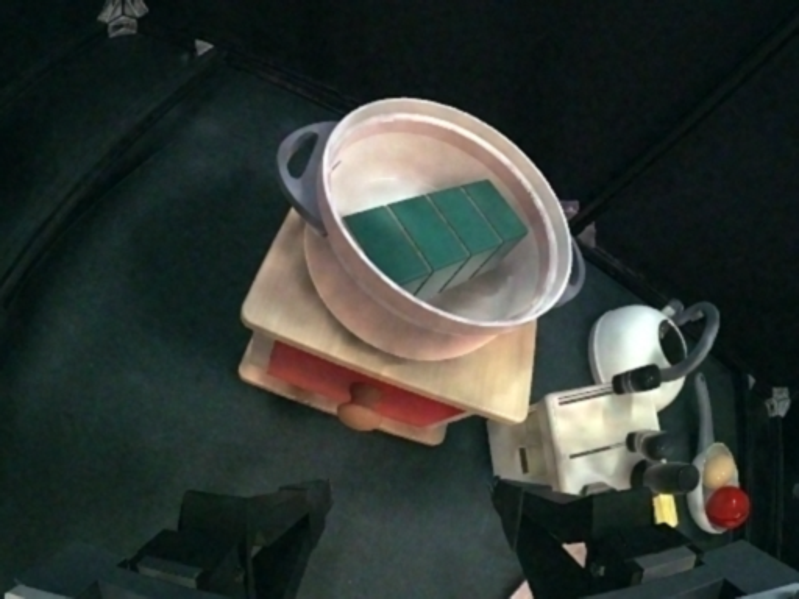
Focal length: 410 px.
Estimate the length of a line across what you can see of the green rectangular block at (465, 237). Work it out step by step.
Physical size: about 4.3 cm
Opposite edges: (459, 187), (470, 276)
Size in the image = sqrt((470 - 459)^2 + (276 - 187)^2) = 90 px
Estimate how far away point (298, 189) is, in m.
0.15
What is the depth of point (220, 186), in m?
0.31
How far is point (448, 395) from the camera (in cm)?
18.8
